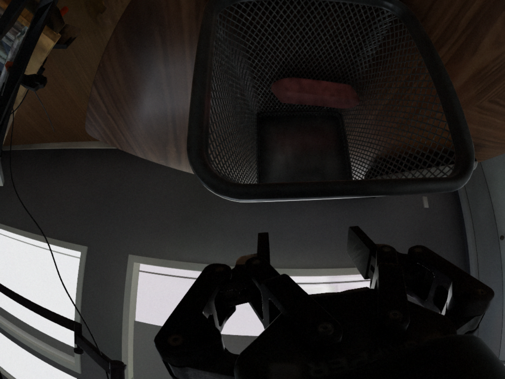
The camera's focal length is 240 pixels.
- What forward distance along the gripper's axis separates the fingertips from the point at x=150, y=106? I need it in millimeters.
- 21 millimeters
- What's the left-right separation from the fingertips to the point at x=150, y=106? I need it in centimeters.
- 12.1 centimeters left
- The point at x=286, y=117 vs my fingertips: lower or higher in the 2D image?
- Higher
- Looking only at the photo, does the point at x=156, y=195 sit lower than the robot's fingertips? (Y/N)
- N
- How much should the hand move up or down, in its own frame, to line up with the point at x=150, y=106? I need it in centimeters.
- 9.8 centimeters up
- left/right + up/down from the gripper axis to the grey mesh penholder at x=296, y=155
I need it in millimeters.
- 8 millimeters left and 58 millimeters up
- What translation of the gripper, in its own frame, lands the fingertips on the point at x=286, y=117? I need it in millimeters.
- 14 millimeters left, 87 millimeters up and 35 millimeters forward
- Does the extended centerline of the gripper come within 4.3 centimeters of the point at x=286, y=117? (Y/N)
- N
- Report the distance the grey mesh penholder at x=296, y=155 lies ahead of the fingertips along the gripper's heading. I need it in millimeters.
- 21 millimeters
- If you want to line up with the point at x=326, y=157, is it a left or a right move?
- Right
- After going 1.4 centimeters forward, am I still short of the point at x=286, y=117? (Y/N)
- Y
